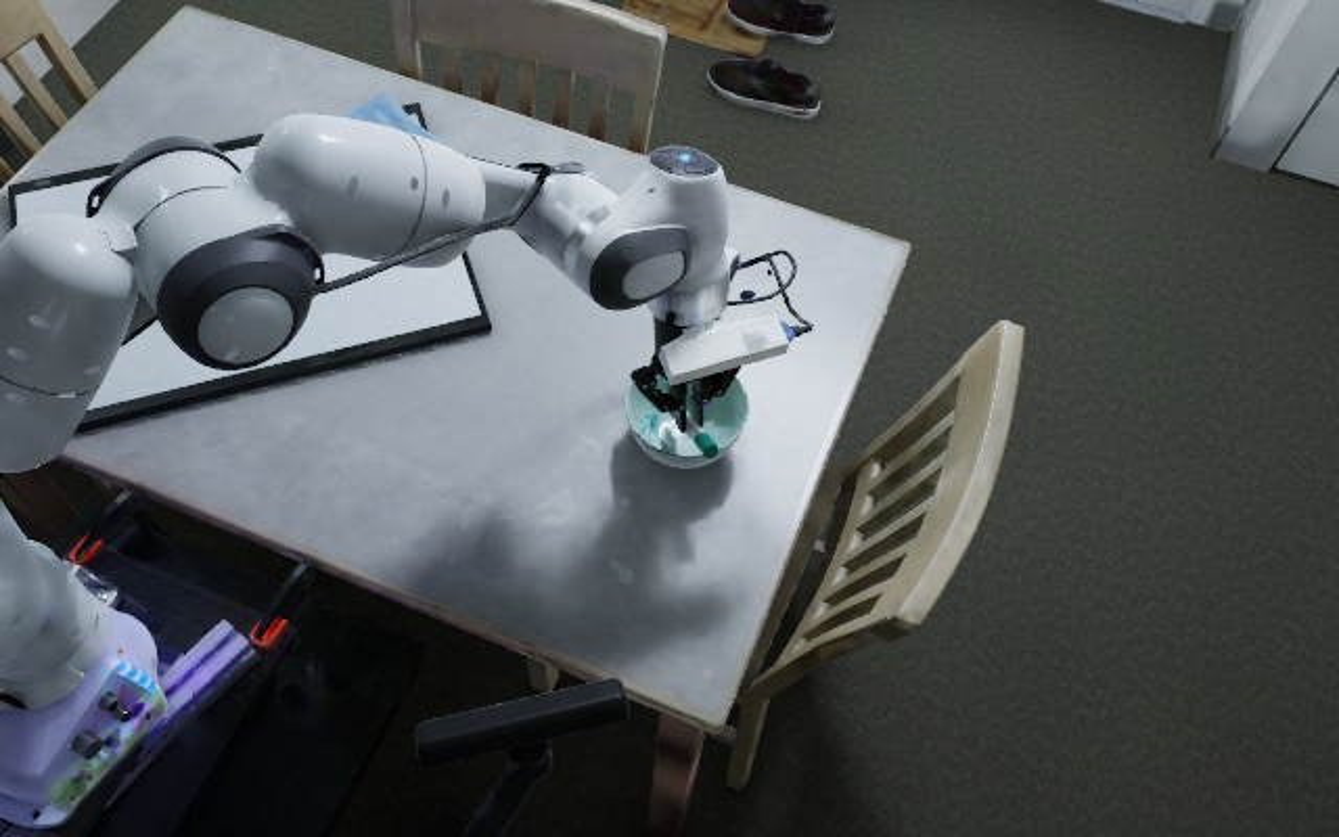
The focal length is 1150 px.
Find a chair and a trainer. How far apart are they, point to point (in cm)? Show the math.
Chair: at (961, 513), depth ≈ 124.7 cm
Trainer: at (766, 74), depth ≈ 276.8 cm
Difference across the image ≈ 93.8 cm
Depth difference = 276.8 − 124.7 = 152.1 cm
Distance = √(difference across the image² + depth difference²) = √(93.8² + 152.1²) = 178.7 cm
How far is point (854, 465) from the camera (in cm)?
174.9
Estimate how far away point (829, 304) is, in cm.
156.5
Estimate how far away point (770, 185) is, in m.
2.71
